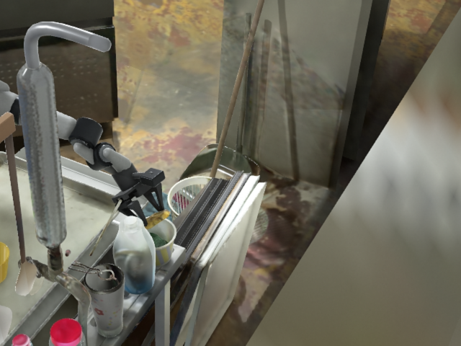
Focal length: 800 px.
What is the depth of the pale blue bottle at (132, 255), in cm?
182.9
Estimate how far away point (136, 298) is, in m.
1.86
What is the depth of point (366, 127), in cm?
368.9
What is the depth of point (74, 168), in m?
2.18
